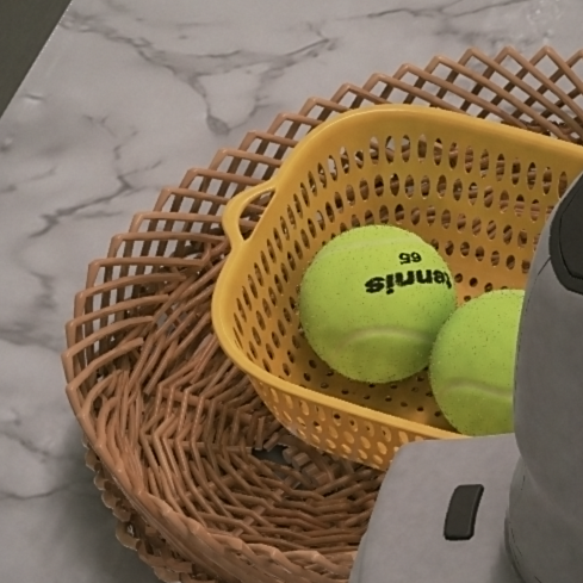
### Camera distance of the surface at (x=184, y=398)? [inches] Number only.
42.9

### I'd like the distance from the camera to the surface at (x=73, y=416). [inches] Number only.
43.5

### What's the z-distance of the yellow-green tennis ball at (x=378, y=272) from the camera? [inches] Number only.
41.3

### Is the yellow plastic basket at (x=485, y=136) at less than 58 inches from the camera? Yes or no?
Yes.

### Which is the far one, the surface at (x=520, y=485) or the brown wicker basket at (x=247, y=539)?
brown wicker basket at (x=247, y=539)

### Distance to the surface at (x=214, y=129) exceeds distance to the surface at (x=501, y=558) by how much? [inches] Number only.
16.1

